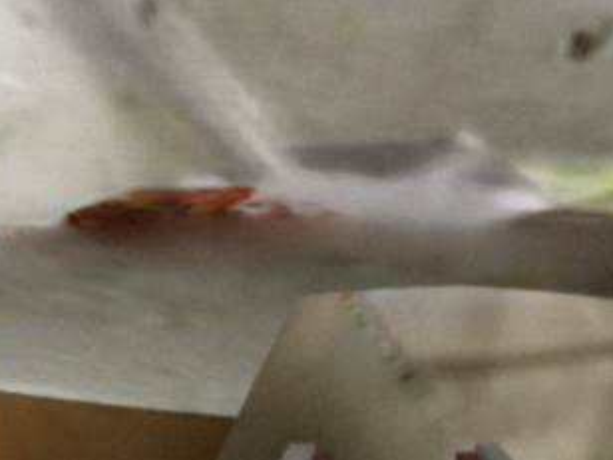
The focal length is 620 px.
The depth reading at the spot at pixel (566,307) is 12.4 centimeters.
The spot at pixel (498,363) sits 12.0 centimeters from the camera.
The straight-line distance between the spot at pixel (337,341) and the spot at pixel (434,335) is 2.0 centimeters.
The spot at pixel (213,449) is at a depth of 11.9 centimeters.
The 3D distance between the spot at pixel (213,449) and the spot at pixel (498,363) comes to 6.1 centimeters.
